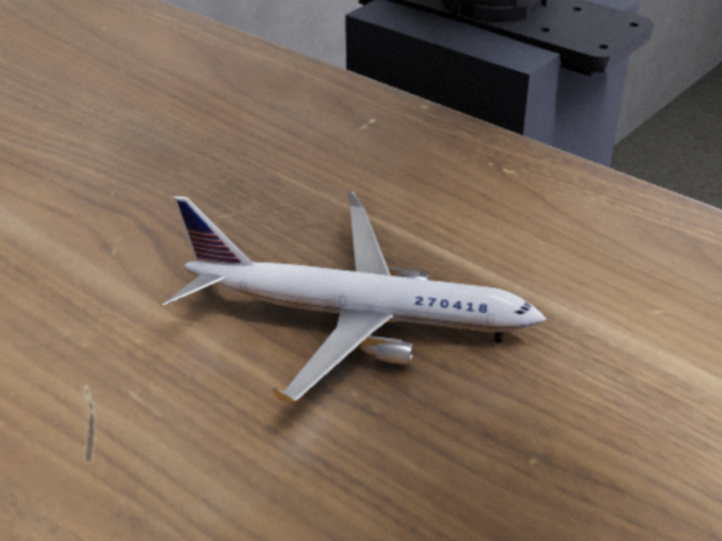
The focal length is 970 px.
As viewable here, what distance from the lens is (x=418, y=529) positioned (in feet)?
1.028

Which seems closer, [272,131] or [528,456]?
[528,456]

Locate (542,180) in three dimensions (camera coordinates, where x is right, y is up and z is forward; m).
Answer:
(0.088, 0.044, 0.476)

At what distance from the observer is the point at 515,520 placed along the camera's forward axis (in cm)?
31.6

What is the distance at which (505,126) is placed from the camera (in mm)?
600

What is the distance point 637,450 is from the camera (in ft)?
1.113

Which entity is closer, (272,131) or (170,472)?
(170,472)

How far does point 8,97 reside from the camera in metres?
0.549

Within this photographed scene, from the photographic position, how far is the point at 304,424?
0.350 metres

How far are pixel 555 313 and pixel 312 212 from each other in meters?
0.126

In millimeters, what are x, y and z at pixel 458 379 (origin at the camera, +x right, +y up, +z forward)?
(37, -41, 367)

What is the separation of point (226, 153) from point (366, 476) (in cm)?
22.4

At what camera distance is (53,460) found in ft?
1.106

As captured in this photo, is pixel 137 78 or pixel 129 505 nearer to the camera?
pixel 129 505

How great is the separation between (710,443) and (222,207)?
0.240 m

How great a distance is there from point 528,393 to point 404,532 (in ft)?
0.260

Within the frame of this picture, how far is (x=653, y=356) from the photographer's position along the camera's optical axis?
377 millimetres
